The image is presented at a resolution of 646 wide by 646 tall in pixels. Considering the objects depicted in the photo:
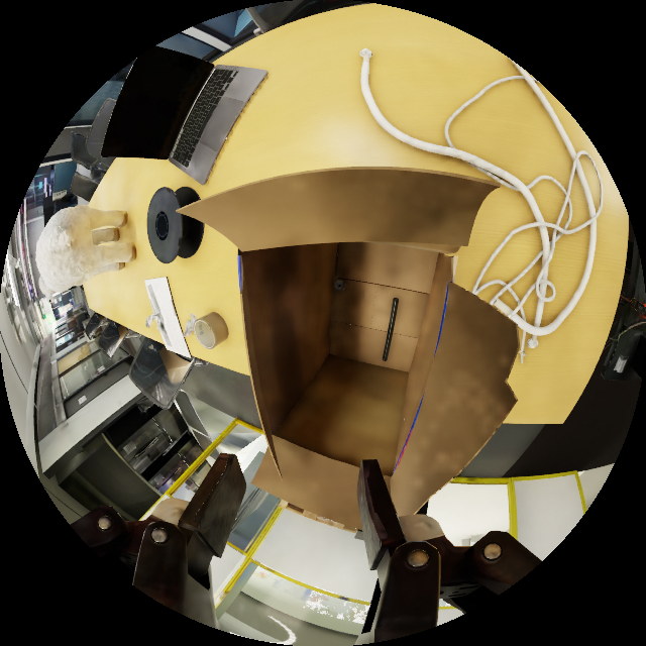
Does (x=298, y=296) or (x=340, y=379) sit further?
(x=340, y=379)

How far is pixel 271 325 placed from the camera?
230 mm

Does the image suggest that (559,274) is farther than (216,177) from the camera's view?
No

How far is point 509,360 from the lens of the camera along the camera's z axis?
5.9 centimetres

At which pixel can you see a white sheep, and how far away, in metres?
(78,262), 0.353 metres

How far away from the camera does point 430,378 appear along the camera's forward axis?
0.14 meters

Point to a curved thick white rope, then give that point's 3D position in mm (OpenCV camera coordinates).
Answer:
(541, 332), at (357, 16, 240)

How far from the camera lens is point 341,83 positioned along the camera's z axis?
0.22 m

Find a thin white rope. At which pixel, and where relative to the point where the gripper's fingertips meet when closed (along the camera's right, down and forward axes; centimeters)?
(556,227), offset (35.1, -19.9, 10.0)

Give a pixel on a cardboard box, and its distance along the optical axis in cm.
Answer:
(430,390), 13.6 cm

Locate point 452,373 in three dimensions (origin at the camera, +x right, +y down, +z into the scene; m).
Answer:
(0.070, 0.028, 0.105)

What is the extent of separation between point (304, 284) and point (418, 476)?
249 millimetres

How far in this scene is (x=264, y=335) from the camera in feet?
0.73

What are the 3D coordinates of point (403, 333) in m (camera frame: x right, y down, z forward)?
(0.140, 0.019, 0.373)

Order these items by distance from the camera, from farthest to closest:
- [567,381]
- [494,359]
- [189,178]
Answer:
1. [189,178]
2. [567,381]
3. [494,359]

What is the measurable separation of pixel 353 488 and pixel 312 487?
47 mm

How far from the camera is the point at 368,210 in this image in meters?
0.09

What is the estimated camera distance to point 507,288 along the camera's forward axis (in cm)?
25.9

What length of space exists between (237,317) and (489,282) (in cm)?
52.8

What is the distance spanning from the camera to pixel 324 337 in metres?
0.41

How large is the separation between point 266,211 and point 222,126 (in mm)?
462

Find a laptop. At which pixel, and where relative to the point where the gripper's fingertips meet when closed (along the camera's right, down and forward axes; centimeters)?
[173, 125], offset (-38.1, -57.3, 24.7)
